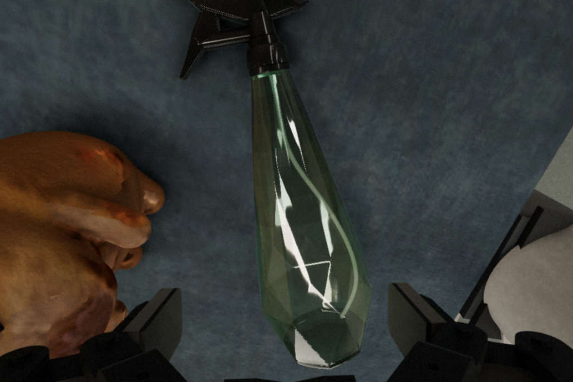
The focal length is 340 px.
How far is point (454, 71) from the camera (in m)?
0.287
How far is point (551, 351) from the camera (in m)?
0.087
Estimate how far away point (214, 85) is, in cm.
27.4
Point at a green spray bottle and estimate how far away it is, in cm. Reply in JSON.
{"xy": [289, 228], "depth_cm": 24.6}
